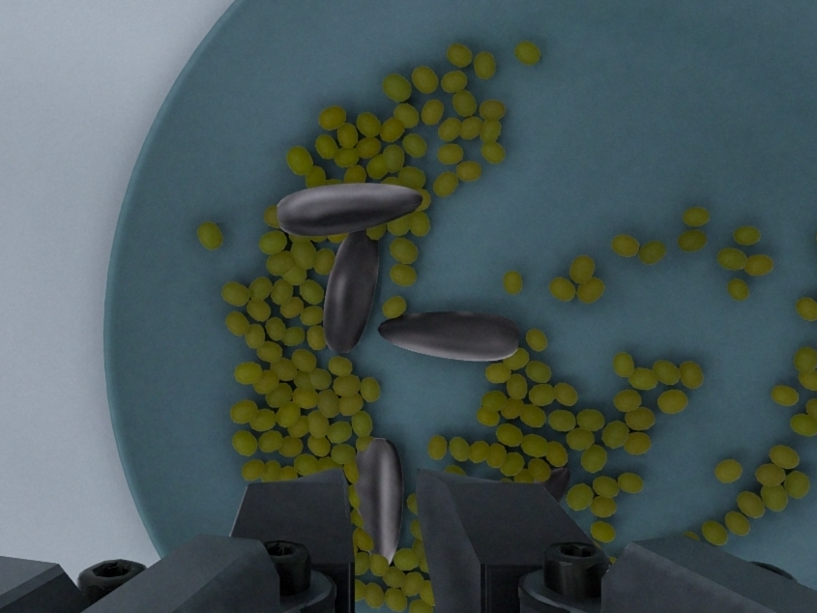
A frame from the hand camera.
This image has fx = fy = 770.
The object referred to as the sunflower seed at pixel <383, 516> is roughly 1.0 inches long.
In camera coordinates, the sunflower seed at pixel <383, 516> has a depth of 6.2 inches.
